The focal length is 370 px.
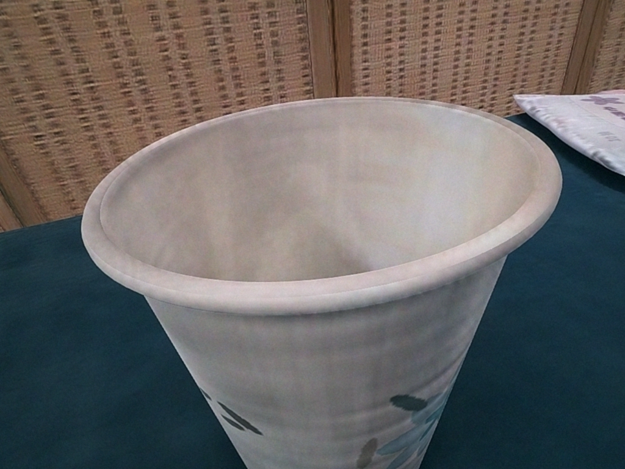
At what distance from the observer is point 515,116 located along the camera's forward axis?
32.4cm

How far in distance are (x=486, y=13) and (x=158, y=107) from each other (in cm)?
52.7

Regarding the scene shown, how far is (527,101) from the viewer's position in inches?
12.28

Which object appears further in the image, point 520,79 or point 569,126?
point 520,79

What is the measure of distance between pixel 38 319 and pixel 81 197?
448 mm

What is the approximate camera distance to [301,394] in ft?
0.163

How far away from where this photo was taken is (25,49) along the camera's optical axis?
0.442 meters

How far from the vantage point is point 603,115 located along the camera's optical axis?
0.254m

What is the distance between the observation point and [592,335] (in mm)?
127

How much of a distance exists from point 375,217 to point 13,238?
235mm

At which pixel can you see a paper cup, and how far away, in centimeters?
(299, 352), 4.3 centimeters

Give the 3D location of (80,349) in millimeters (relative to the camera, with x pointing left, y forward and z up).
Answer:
(91, 145, -45)

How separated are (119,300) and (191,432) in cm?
8.1

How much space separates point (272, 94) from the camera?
1.806ft

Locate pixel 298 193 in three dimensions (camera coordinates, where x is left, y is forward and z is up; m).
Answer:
(0.004, 0.103, 0.011)

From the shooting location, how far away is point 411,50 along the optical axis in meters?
0.583

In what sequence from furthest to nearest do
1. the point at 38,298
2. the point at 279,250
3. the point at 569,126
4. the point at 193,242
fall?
the point at 569,126
the point at 38,298
the point at 279,250
the point at 193,242

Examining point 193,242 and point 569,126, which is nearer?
point 193,242
